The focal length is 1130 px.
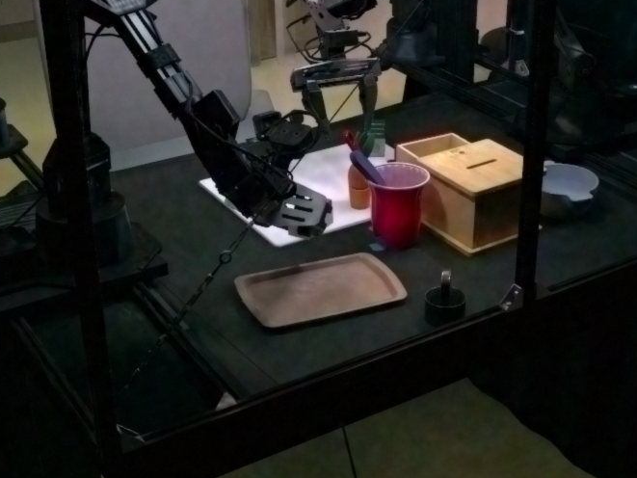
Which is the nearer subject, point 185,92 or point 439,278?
point 185,92

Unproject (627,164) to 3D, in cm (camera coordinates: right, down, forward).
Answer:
(55.7, -13.5, 200.6)

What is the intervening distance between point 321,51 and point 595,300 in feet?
2.063

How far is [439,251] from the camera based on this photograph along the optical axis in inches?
68.10

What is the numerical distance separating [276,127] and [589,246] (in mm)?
538

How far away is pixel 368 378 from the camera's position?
1443mm

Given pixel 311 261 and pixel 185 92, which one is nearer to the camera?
pixel 185 92

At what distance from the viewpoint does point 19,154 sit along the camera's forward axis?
2.049m

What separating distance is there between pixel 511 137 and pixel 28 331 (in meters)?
1.011

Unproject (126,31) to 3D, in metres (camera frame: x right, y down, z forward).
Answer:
(-0.237, -0.257, 1.414)

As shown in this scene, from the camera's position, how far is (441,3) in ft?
7.880

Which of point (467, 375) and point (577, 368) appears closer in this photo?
point (467, 375)

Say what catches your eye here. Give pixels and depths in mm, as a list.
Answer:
- metal kitchenware (440, 306): 1519 mm
- tray (320, 293): 1618 mm
- red cup (399, 207): 1694 mm

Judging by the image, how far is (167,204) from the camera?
188.9cm

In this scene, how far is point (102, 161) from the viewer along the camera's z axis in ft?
5.322

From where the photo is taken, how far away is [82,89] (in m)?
1.555

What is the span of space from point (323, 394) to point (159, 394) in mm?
203

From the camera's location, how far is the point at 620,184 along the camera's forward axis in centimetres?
193.1
